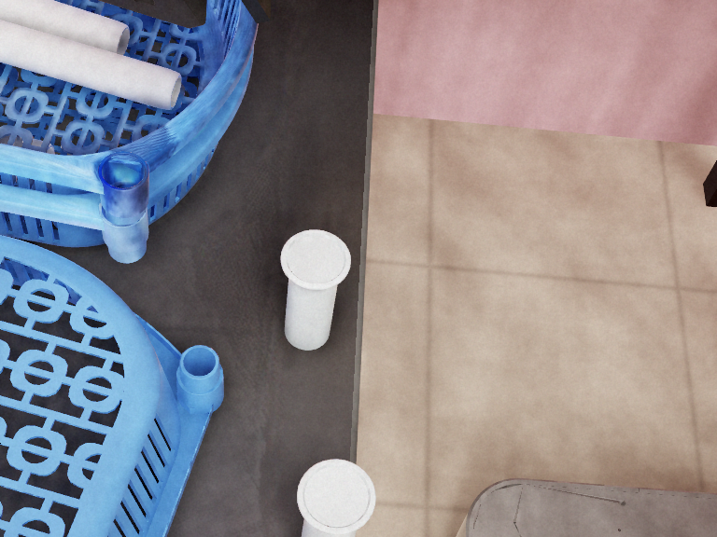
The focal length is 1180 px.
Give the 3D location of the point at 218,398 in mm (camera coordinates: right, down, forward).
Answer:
(-64, 60, 541)

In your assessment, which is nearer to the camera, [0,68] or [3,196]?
[3,196]

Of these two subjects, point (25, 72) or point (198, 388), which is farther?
point (25, 72)

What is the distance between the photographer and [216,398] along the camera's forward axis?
0.538m

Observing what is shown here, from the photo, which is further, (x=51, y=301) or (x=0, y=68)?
(x=0, y=68)

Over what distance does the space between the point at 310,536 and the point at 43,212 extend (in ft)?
0.616

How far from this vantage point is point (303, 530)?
48.9 cm

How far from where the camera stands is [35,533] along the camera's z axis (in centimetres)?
44.8

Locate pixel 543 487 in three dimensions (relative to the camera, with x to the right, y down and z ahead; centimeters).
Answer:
(15.9, 18.8, 101.2)

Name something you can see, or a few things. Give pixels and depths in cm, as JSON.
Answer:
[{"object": "white plastic cylinder", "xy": [314, 258], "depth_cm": 52.1}, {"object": "blue plastic basket", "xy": [223, 44], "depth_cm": 61.9}, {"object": "blue plastic tray", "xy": [149, 381], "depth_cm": 48.9}]

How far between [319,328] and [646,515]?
1.829 feet

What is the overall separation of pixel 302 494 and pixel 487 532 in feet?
1.827

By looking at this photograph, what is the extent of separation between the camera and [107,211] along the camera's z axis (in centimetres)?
51.8

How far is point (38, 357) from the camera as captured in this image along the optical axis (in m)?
0.487

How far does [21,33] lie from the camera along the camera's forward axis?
587 millimetres

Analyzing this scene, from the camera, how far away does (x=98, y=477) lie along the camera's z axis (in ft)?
1.516

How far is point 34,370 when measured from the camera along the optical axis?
19.06 inches

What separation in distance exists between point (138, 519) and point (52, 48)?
0.241m
